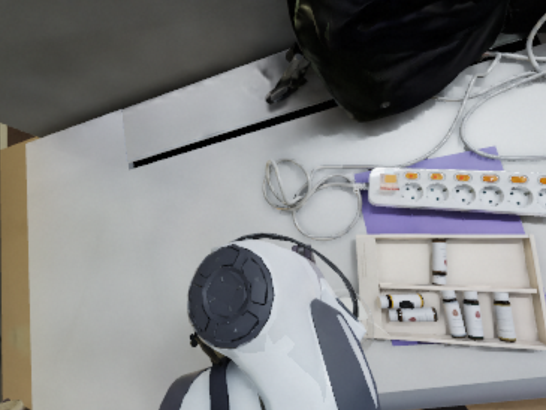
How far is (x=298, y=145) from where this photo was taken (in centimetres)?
77.1

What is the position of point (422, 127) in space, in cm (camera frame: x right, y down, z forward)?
(29.7, -16.0, 71.9)

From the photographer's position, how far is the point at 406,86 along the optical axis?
592 millimetres

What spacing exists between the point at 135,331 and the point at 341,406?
0.685 metres

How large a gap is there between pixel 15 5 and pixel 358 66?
1.914 ft

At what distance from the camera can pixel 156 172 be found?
843mm

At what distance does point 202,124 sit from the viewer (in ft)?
2.727

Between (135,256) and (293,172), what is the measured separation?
430 millimetres

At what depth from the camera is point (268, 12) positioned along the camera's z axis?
2.249 feet

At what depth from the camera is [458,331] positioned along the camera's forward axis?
640 millimetres

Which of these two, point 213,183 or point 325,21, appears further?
point 213,183

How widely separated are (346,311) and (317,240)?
0.367 m

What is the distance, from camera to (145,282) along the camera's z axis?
31.97 inches

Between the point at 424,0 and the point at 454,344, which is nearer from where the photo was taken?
the point at 424,0

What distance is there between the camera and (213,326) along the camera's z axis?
0.241m

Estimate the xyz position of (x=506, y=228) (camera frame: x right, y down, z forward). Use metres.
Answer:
(0.413, 0.037, 0.666)

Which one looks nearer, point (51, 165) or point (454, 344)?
point (454, 344)
